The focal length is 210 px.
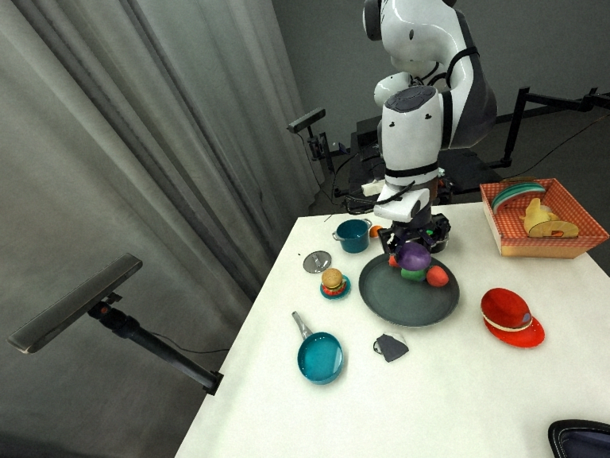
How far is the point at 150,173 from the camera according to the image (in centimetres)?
97.3

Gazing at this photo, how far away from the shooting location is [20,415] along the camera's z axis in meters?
0.597

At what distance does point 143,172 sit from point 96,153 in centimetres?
15.5

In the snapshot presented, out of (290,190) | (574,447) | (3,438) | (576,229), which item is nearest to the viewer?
(574,447)

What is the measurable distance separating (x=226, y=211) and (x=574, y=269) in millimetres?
1428

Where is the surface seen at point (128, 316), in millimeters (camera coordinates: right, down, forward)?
(-352, 175, 421)

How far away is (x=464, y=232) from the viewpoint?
2.294 feet

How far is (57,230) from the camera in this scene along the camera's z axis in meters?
0.695

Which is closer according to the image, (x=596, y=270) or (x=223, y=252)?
(x=596, y=270)

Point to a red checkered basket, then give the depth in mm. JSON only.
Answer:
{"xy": [574, 231], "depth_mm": 472}

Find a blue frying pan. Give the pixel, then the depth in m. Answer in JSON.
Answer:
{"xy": [313, 358], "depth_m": 0.538}

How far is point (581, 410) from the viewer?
350 mm

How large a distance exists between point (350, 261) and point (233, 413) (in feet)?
1.723

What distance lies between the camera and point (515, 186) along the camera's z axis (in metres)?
0.648

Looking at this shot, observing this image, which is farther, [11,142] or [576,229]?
[11,142]

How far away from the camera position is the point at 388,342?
0.512 meters

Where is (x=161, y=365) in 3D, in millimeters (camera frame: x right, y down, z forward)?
(-648, 615, 954)

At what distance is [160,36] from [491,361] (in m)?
1.697

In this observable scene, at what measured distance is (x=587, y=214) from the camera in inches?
19.95

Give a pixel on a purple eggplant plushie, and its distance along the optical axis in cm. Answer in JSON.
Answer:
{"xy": [415, 254], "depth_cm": 48.0}
